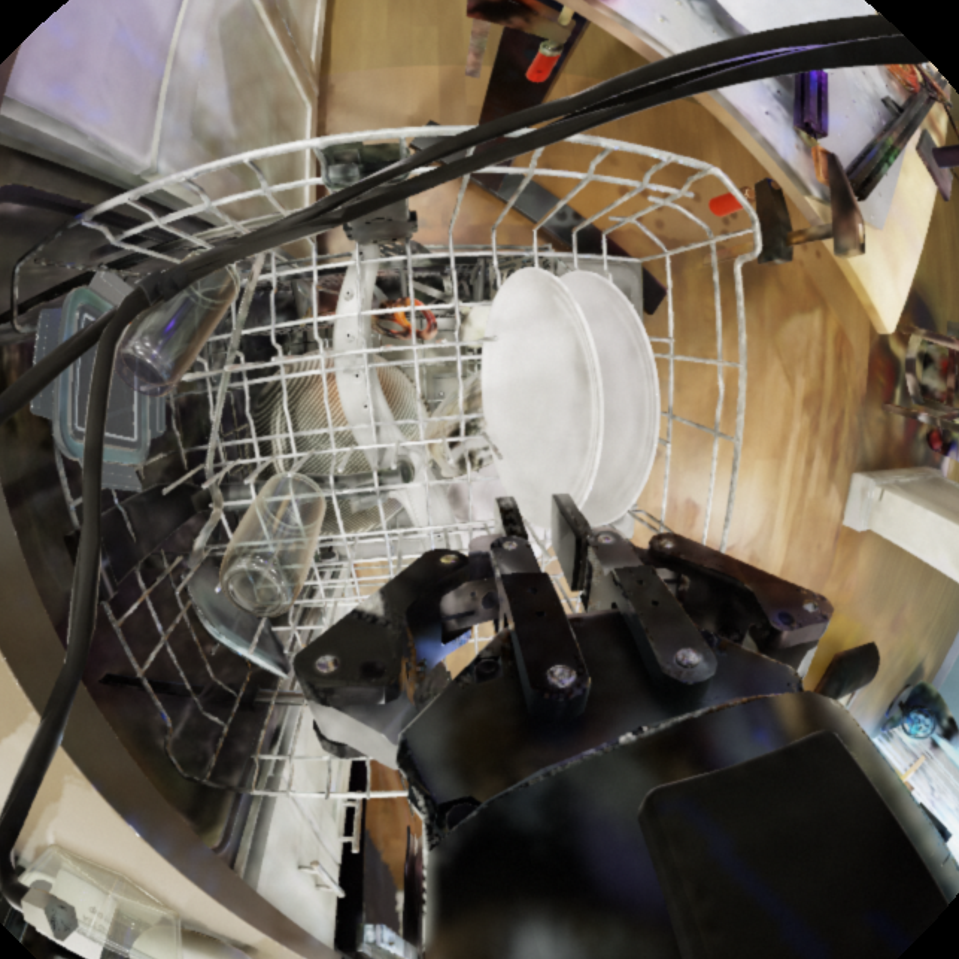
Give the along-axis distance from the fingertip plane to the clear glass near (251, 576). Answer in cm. 8.9 cm
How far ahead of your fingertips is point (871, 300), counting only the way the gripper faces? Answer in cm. 15.5 cm
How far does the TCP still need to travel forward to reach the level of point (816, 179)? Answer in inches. 5.6 in
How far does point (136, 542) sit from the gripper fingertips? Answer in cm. 38.6 cm
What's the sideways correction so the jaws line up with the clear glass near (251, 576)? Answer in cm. 17.4 cm to the left
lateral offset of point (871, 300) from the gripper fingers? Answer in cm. 38.9 cm to the right
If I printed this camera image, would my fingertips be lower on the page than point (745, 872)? no
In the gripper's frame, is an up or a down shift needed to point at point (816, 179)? up
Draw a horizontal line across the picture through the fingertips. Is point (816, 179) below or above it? above
